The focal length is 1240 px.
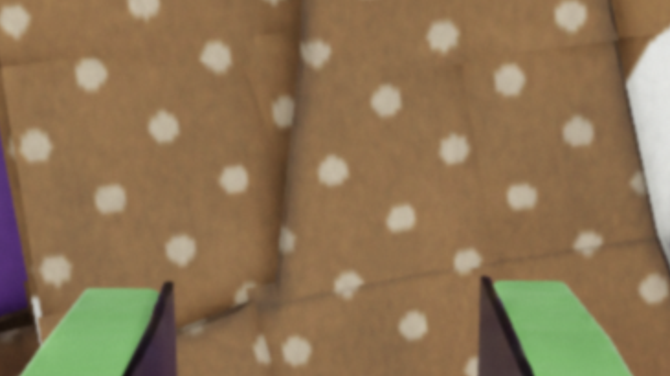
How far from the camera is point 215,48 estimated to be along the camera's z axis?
0.351 m

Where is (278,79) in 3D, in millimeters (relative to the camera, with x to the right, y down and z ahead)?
(-16, -31, 354)

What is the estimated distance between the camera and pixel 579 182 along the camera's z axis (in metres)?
0.362

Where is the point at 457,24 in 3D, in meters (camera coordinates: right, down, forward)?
(0.034, -0.046, 0.345)

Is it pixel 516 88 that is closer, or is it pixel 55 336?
pixel 55 336

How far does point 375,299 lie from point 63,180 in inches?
3.84

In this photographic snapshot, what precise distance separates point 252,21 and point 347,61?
30 millimetres

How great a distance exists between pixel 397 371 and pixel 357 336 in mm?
17

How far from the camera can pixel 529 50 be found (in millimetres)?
348

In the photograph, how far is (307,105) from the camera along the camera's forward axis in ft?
1.141

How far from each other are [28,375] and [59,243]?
0.879 ft

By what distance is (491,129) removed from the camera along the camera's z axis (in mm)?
357

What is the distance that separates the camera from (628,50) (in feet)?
1.152

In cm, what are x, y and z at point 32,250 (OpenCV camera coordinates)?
(-8.6, 1.8, 35.2)

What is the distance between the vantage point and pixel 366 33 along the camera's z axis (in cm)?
34.4

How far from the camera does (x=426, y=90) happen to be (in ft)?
1.156

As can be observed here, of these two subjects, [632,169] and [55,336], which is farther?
[632,169]

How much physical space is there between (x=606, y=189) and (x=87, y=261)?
0.152 m

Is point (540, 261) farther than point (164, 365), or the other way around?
point (540, 261)

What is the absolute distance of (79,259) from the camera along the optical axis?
1.160 ft

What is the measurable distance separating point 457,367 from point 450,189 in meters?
0.057
